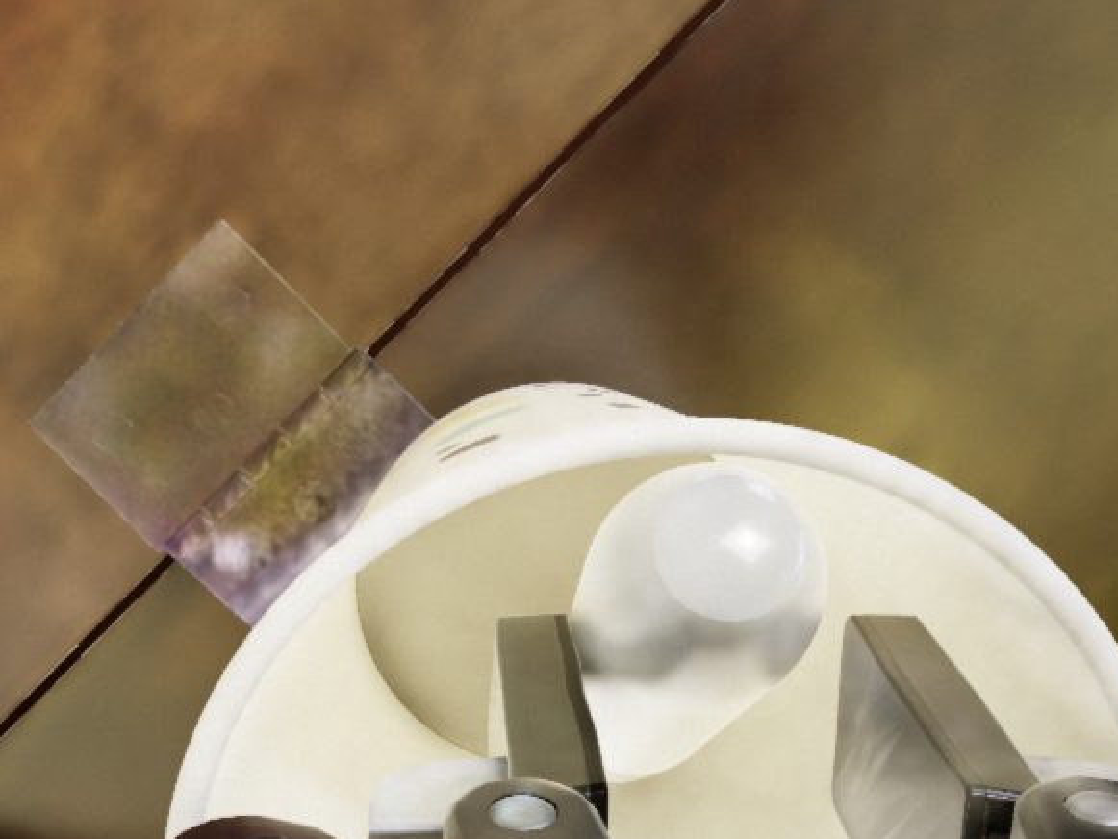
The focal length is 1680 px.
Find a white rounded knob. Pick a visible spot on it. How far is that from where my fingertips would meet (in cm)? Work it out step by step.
Where the fingertips would meet: at (697, 709), depth ≈ 17.0 cm
White rounded knob: at (711, 582), depth ≈ 12.3 cm
Forward = object depth - fingertip depth = 12.3 - 17.0 = -4.7 cm
Right of the fingertips ≈ -0.7 cm
Down from the fingertips ≈ -1.5 cm
Total distance = √(forward² + right² + down²) = √((-4.7)² + (-0.7)² + (-1.5)²) = 5.0 cm
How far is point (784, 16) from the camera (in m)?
0.236
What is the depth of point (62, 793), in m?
0.264
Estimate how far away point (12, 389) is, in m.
0.252
